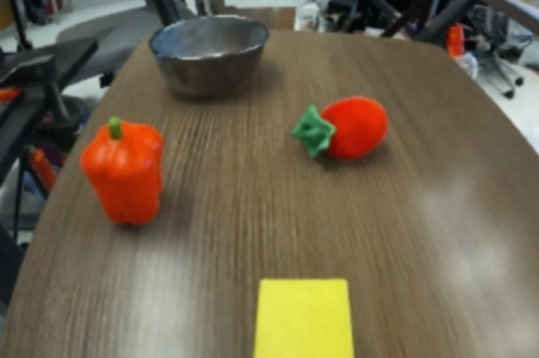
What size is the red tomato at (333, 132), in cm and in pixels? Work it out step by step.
True span: about 6.4 cm
Edges: (301, 140), (387, 119)
Apparent span = sqrt((387 - 301)^2 + (140 - 119)^2) = 89 px
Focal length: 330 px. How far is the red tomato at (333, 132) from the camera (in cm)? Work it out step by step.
Distance = focal length * true span / apparent span = 330 * 6.4 / 89 = 23.7 cm
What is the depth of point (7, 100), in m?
0.25
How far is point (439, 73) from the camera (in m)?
0.39
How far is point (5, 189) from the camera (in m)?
1.01
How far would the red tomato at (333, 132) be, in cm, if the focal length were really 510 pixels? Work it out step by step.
Distance = focal length * true span / apparent span = 510 * 6.4 / 89 = 36.7 cm
